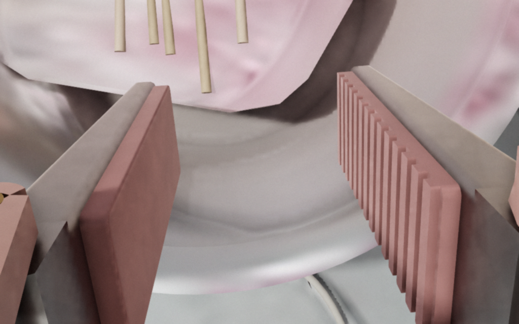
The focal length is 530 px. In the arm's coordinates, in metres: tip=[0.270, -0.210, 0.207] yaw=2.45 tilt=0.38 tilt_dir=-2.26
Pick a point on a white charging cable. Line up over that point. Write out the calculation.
White charging cable: at (337, 314)
Spot straight below the gripper: (254, 143)
Error right in the image ≈ 0.037 m
Error up in the image ≈ -0.095 m
Image right, in the arm's axes = (cos(yaw), sin(yaw)) = (cos(2.45), sin(2.45)) = (-0.770, 0.638)
Image up, in the arm's axes = (-sin(yaw), cos(yaw)) = (-0.638, -0.770)
Move = error right · image right + error up · image up = 0.037 · (-0.770, 0.638) + (-0.095) · (-0.638, -0.770) = (0.032, 0.097) m
Goal = tip + move = (0.270, -0.210) + (0.032, 0.097) = (0.302, -0.113) m
Distance to move = √(0.032² + 0.097²) = 0.102 m
Lined up before moving (within 0.02 m)? 0.102 ≥ 0.02, so no
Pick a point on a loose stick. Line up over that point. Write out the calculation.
Loose stick: at (153, 14)
Spot straight below the gripper: (254, 143)
Error right in the image ≈ -0.039 m
Error up in the image ≈ 0.056 m
Image right, in the arm's axes = (cos(yaw), sin(yaw)) = (cos(2.45), sin(2.45)) = (-0.770, 0.638)
Image up, in the arm's axes = (-sin(yaw), cos(yaw)) = (-0.638, -0.770)
Move = error right · image right + error up · image up = -0.039 · (-0.770, 0.638) + 0.056 · (-0.638, -0.770) = (-0.006, -0.068) m
Goal = tip + move = (0.270, -0.210) + (-0.006, -0.068) = (0.264, -0.278) m
Distance to move = √((-0.006)² + (-0.068)²) = 0.068 m
Lined up before moving (within 0.02 m)? 0.068 ≥ 0.02, so no
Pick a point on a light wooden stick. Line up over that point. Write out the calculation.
Light wooden stick: at (242, 9)
Spot straight below the gripper: (254, 143)
Error right in the image ≈ 0.000 m
Error up in the image ≈ 0.055 m
Image right, in the arm's axes = (cos(yaw), sin(yaw)) = (cos(2.45), sin(2.45)) = (-0.770, 0.638)
Image up, in the arm's axes = (-sin(yaw), cos(yaw)) = (-0.638, -0.770)
Move = error right · image right + error up · image up = 0.000 · (-0.770, 0.638) + 0.055 · (-0.638, -0.770) = (-0.035, -0.042) m
Goal = tip + move = (0.270, -0.210) + (-0.035, -0.042) = (0.235, -0.252) m
Distance to move = √((-0.035)² + (-0.042)²) = 0.055 m
Lined up before moving (within 0.02 m)? 0.055 ≥ 0.02, so no
